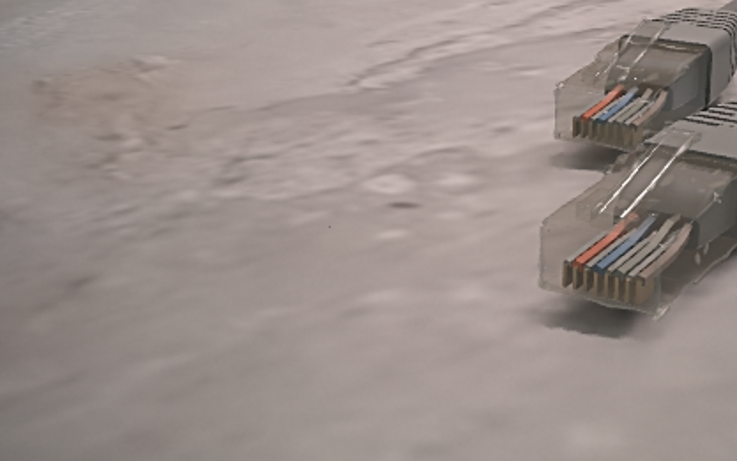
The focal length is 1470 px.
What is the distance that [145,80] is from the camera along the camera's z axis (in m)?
0.208

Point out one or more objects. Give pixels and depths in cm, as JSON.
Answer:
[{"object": "grey ethernet cable", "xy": [690, 181], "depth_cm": 13.6}]

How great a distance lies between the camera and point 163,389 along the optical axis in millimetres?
122

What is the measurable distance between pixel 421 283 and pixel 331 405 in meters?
0.024

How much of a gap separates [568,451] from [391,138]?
7.6cm

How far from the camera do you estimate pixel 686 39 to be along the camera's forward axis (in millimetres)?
182

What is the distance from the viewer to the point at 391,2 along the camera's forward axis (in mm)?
248

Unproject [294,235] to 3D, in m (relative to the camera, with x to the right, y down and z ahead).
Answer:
(-0.007, 0.000, 0.152)

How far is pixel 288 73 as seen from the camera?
0.685 feet

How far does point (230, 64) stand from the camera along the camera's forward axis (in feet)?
0.704

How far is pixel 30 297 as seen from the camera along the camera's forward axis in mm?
141

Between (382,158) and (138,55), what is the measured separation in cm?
6.2

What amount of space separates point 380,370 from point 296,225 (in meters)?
0.035

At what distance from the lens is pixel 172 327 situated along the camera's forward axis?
0.437ft

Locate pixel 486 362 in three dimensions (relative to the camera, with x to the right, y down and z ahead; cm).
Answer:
(1.0, 1.1, 12.3)
